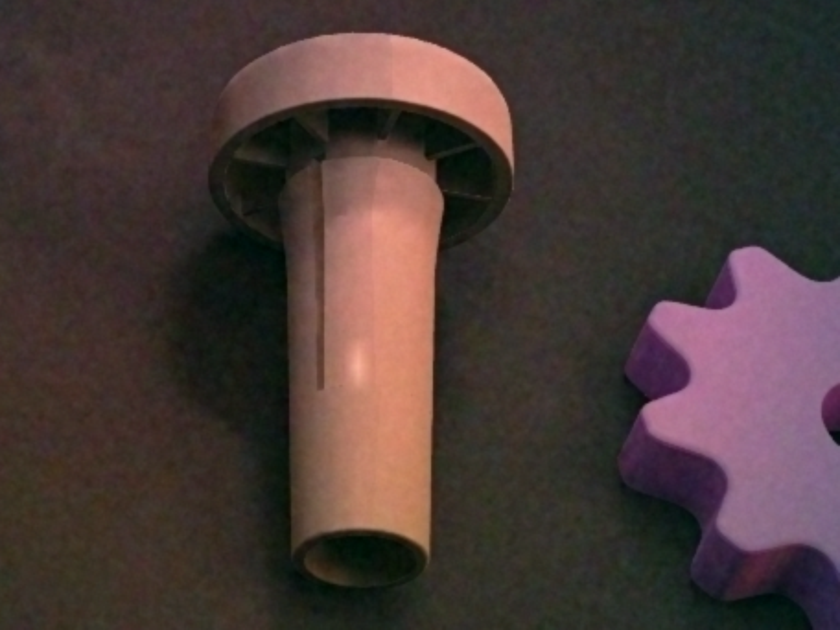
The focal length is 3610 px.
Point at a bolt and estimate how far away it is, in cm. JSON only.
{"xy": [433, 168], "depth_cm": 39.1}
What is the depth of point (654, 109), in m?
0.438
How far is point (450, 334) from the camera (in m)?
0.404
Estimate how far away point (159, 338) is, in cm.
39.4
